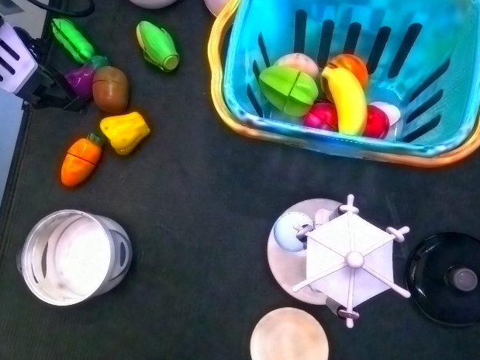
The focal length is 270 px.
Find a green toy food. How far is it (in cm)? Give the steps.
Position in the image: (271, 88)
Opposite edges: (268, 99), (283, 66)
Apparent size = √((283 − 268)² + (99 − 66)²) = 36 px
True size ≈ 4.2 cm
Depth = focal length × true size ÷ apparent size = 270 × 4.2 ÷ 36 = 31.5 cm
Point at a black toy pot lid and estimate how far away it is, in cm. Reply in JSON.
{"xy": [452, 274], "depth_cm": 32.7}
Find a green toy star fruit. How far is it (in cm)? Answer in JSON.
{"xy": [303, 101], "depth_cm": 32.3}
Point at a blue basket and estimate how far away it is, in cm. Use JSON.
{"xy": [443, 16], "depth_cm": 28.5}
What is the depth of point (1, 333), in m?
0.393
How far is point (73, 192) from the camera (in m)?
0.406
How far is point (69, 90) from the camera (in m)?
0.358
